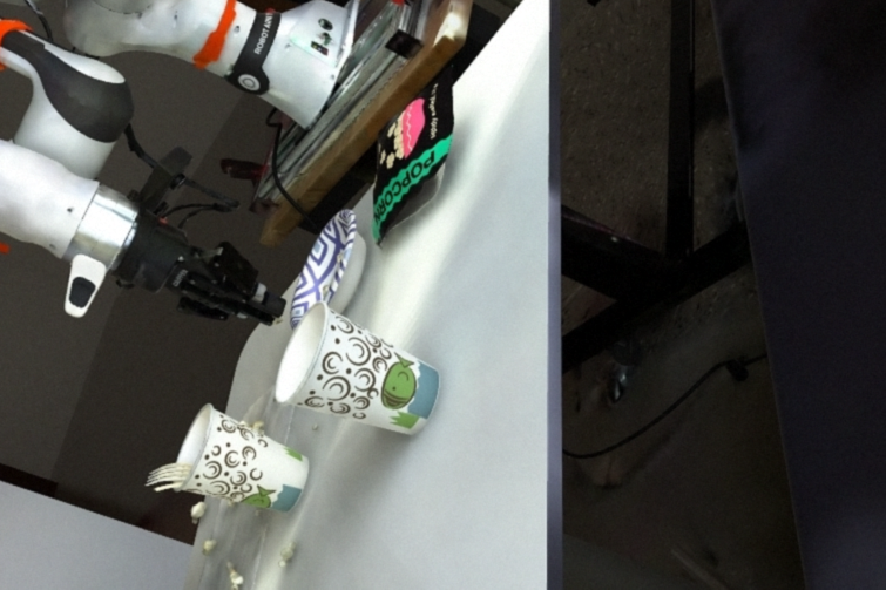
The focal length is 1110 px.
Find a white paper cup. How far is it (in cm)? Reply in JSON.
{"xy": [372, 368], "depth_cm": 87.5}
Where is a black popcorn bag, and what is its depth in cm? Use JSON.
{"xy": [416, 170], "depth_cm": 107.8}
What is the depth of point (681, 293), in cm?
178.1
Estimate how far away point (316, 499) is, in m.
1.056
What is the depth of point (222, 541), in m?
1.265
